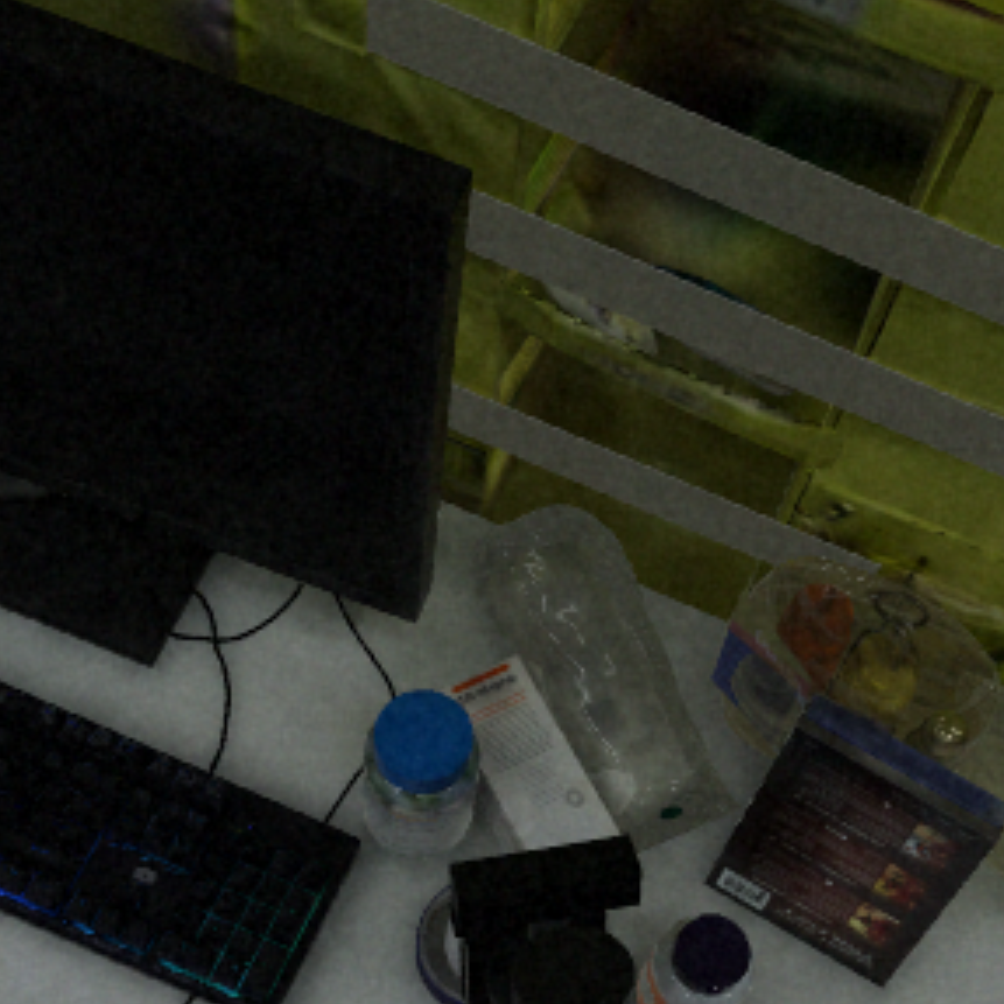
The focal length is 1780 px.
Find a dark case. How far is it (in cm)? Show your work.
Pixel: (893, 862)
Edges: (759, 787), (951, 899)
Size in pixels = √((951 − 759)² + (899 − 787)²) = 222 px
Physical size ≈ 13.7 cm
Distance = focal length × physical size ÷ size in pixels = 1780 × 13.7 ÷ 222 = 109.8 cm
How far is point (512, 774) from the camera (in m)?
1.138
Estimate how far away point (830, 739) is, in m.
1.062
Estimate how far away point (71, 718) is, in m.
1.136
